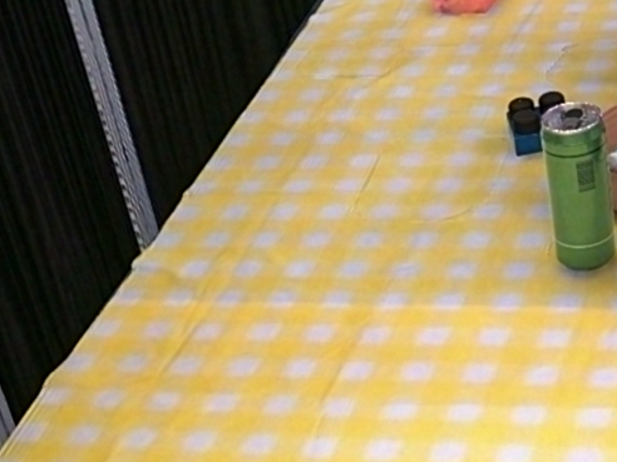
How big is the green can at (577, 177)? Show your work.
True span: about 15.2 cm
Edge pixels: (570, 102), (587, 270)
Span in the image = sqrt((587 - 570)^2 + (270 - 102)^2) = 169 px
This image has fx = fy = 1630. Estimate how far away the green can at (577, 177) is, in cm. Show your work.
Distance = focal length * true span / span in the image = 1630 * 15.2 / 169 = 146.6 cm
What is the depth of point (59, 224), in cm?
216.9
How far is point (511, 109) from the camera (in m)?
1.715
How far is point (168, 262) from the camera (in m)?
1.645
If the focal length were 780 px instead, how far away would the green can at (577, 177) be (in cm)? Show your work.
Distance = focal length * true span / span in the image = 780 * 15.2 / 169 = 70.2 cm
